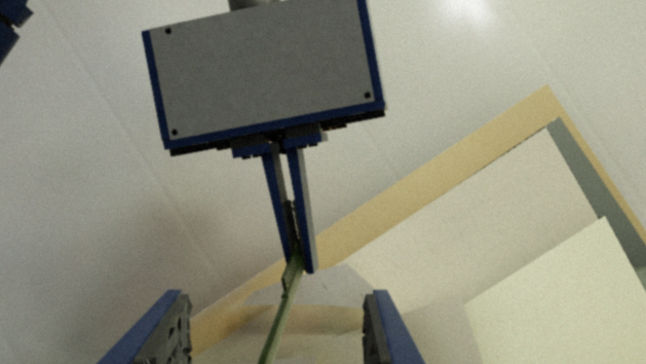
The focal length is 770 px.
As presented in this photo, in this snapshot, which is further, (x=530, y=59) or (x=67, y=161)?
(x=530, y=59)

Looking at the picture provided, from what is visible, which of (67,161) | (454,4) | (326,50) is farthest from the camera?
(454,4)

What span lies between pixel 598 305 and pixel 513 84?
0.36m

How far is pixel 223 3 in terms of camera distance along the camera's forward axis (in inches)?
45.73

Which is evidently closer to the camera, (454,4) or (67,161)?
(67,161)

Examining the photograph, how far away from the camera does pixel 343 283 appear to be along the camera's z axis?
107.1 cm

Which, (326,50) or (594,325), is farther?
(594,325)

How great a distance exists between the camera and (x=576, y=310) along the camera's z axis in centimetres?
113.9

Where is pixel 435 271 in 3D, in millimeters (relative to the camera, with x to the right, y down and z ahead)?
(166, 132, 1126)

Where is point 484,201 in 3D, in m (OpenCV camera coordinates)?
(0.240, 0.028, 1.144)

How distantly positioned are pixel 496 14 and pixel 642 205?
370mm

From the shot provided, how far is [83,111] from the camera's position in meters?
1.13

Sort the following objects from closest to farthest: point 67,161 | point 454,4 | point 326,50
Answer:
1. point 326,50
2. point 67,161
3. point 454,4

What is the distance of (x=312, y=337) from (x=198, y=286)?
0.593ft

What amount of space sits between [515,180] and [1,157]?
755 mm

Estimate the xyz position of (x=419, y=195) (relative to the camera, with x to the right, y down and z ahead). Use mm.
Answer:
(144, 21, 1141)

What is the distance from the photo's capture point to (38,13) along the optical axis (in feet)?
3.73

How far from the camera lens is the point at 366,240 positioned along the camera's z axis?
44.38 inches

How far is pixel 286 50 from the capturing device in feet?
1.67

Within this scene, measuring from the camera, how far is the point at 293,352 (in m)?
1.09

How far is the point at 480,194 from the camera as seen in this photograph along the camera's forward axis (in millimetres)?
1144

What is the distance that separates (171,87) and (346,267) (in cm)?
60.9

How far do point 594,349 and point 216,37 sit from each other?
2.798 ft
